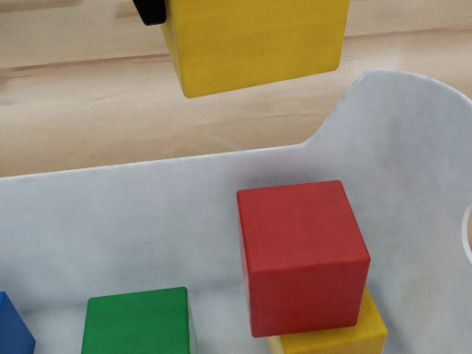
Q1. Before the grasp: does the red cube at pixel x=281, y=245 fit within a 0.5 in grip aperture? Yes or no?
A1. No

Q2. What's the camera depth reading for the red cube at pixel x=281, y=245, in inches? Round it.
A2. About 5 in

